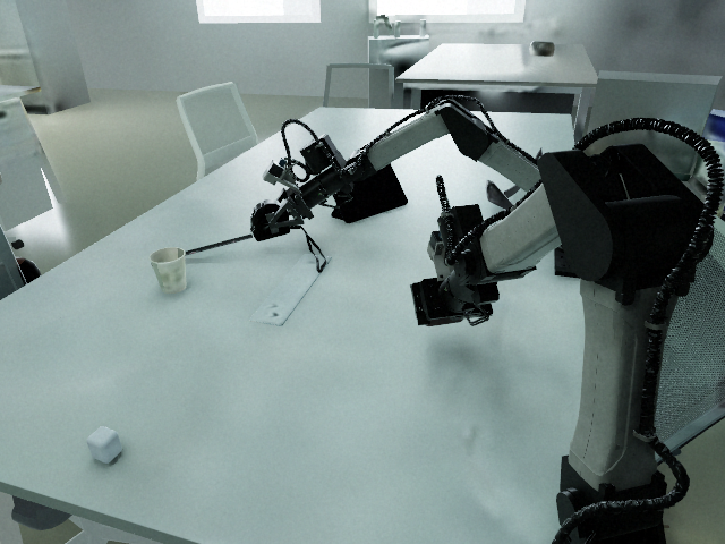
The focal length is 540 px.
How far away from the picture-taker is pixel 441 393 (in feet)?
2.803

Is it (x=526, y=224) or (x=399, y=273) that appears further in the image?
(x=399, y=273)

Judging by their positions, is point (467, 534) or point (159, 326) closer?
point (467, 534)

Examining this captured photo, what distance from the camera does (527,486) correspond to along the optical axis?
27.63 inches

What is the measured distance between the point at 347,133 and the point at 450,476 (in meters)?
1.763

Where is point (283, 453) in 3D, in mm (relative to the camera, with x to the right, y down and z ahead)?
(-111, 255, 746)

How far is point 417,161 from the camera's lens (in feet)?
6.219

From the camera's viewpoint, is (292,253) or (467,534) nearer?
(467,534)

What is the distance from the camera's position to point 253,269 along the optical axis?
1217 mm

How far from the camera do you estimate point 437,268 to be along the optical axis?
0.855 metres

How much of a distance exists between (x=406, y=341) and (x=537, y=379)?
0.229 m

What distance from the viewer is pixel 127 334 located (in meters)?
0.995

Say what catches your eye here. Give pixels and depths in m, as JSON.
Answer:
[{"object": "white rounded cube", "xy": [107, 450], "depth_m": 0.717}, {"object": "black tape measure", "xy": [267, 207], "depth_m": 1.215}, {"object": "white paper cup", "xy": [168, 280], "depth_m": 1.104}, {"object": "white flat strip", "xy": [305, 269], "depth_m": 1.211}]

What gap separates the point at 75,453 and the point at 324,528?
1.243 feet

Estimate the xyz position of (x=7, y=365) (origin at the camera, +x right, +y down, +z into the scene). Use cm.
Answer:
(-62.6, 16.5, 91.6)

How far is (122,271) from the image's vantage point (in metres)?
1.212

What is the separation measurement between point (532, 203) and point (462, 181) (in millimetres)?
1182

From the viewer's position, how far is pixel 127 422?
0.798m
